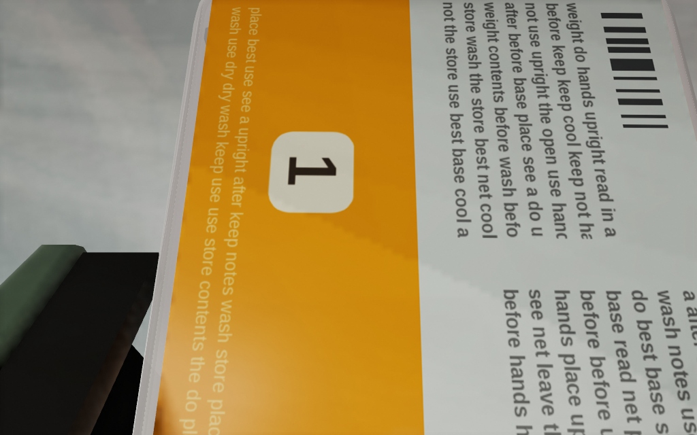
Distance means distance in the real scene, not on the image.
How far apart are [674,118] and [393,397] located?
4.0 cm

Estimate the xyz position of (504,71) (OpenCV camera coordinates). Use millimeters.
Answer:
(16, -15, 74)

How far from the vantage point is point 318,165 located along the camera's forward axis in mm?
68

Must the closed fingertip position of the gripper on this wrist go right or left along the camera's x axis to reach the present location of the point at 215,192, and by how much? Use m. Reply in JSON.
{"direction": "left", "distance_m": 0.022}

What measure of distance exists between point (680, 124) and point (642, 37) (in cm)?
1.1

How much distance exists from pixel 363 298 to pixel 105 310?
22 millimetres

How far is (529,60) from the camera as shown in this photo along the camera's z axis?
74 mm

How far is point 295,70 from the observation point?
74mm

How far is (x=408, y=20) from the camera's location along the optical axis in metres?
0.08

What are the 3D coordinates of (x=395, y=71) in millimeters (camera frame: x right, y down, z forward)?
(5, -15, 74)

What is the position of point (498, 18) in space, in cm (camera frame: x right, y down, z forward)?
(1.6, -2.2, 7.7)

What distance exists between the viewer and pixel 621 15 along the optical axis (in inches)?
3.03

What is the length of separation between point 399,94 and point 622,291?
2.9 centimetres

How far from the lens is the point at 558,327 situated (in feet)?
0.20

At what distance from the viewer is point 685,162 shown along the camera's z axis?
68 millimetres

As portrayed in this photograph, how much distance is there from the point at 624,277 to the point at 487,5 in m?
0.03

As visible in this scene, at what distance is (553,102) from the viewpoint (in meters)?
0.07

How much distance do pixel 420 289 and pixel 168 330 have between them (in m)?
0.02

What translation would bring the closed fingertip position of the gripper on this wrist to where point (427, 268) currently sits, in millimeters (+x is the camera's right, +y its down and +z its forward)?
(-2, -6, -15)

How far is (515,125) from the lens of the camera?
0.231 ft

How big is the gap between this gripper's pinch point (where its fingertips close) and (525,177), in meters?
0.02
